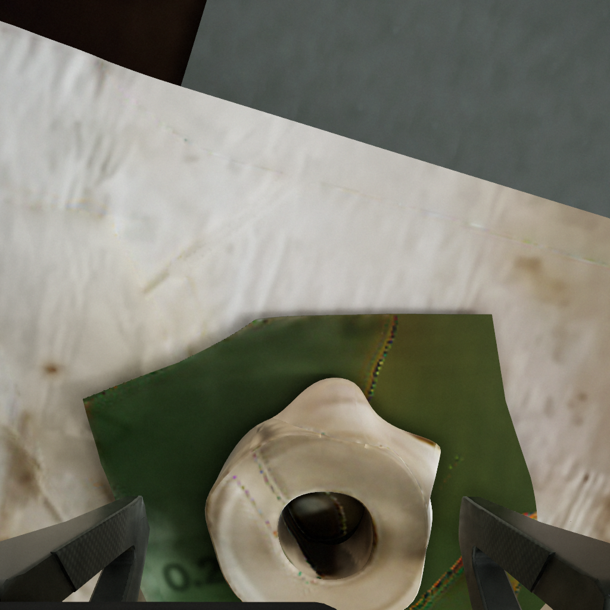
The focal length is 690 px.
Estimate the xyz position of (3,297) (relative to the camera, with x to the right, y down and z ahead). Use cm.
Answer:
(-8.1, -0.2, 18.4)

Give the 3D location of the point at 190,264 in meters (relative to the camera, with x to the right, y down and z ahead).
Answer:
(-0.030, -0.011, 0.181)

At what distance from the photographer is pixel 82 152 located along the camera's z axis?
0.175 metres

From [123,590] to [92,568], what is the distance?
2.8cm

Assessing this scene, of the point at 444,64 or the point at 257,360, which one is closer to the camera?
the point at 257,360

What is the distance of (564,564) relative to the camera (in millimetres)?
114

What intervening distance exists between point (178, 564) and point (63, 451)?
4.6cm

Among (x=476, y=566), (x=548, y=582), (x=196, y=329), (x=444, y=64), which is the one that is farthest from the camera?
(x=444, y=64)

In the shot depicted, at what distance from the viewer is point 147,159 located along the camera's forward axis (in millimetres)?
174

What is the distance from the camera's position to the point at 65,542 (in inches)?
4.91

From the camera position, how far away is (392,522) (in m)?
0.174

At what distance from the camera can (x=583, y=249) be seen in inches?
6.96

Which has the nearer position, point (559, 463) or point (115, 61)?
point (559, 463)

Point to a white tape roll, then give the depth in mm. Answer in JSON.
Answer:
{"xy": [293, 473], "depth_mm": 172}

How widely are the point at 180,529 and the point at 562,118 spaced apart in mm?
402

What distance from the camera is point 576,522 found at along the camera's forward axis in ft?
0.639

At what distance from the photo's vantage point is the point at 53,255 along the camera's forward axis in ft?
0.594

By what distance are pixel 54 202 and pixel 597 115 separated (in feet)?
1.355
